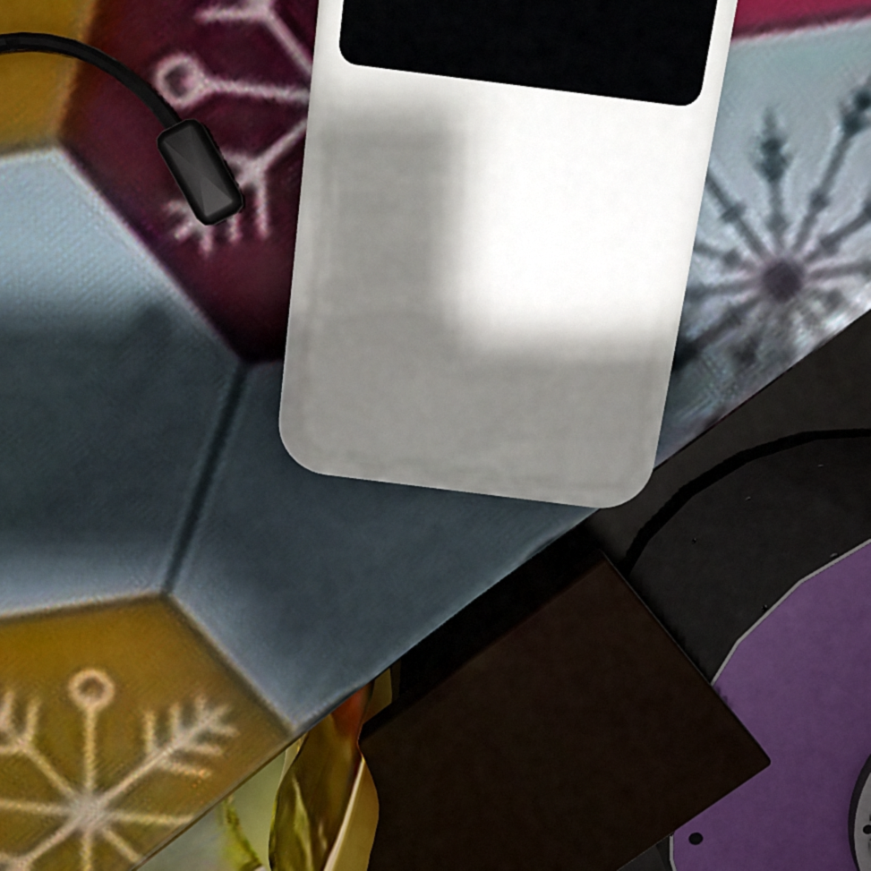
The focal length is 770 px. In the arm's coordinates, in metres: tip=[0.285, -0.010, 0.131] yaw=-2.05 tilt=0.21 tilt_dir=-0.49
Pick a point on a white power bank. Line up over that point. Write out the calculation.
White power bank: pixel (436, 365)
Spot straight below the gripper: (431, 397)
Error right in the image ~ 0.000 m
Error up in the image ~ 0.006 m
Image right, in the arm's axes = (cos(yaw), sin(yaw)) = (cos(-2.05), sin(-2.05)) = (-0.461, -0.887)
Image up, in the arm's axes = (-sin(yaw), cos(yaw)) = (0.887, -0.461)
Move = error right * image right + error up * image up = 0.000 * (-0.461, -0.887) + 0.006 * (0.887, -0.461) = (0.005, -0.003) m
Goal = tip + move = (0.285, -0.010) + (0.005, -0.003) = (0.290, -0.013) m
Distance to move = sqrt(0.005**2 + (-0.003)**2) = 0.006 m
Lined up to begin with (within 0.02 m)? 0.006 < 0.02, so yes
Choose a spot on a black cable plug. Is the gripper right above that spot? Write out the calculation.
Black cable plug: pixel (210, 209)
Spot straight below the gripper: (431, 397)
Error right in the image ~ -0.044 m
Error up in the image ~ 0.033 m
Image right, in the arm's axes = (cos(yaw), sin(yaw)) = (cos(-2.05), sin(-2.05)) = (-0.461, -0.887)
Image up, in the arm's axes = (-sin(yaw), cos(yaw)) = (0.887, -0.461)
Move = error right * image right + error up * image up = -0.044 * (-0.461, -0.887) + 0.033 * (0.887, -0.461) = (0.050, 0.024) m
Goal = tip + move = (0.285, -0.010) + (0.050, 0.024) = (0.335, 0.014) m
Distance to move = sqrt(0.050**2 + 0.024**2) = 0.055 m
Lined up (within 0.02 m)? 0.055 >= 0.02, so no
